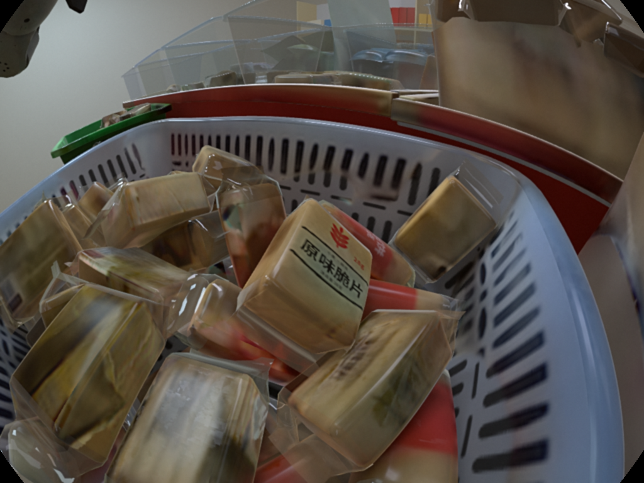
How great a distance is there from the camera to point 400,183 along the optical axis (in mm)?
204

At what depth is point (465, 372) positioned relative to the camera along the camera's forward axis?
4.33 inches

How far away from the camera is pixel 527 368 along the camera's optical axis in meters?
0.069

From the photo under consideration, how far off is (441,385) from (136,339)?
14.1 cm

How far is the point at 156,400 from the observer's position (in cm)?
7.4

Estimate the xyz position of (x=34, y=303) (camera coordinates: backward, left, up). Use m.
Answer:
(-0.090, 0.177, -0.038)

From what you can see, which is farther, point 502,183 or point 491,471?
point 502,183

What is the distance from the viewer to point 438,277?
0.185 m

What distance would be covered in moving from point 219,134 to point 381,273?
0.220m

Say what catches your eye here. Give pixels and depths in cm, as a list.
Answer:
- wrapped yellow snack [395,366]: 8.4 cm

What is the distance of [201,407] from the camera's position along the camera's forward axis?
7.3 cm

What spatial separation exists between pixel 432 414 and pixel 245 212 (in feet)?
0.447

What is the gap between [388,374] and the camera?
0.082 m

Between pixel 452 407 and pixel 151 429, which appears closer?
pixel 151 429

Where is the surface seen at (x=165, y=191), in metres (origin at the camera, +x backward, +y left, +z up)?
(-0.137, 0.094, 0.030)

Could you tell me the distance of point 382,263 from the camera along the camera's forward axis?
6.91 inches

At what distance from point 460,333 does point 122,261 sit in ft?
0.654
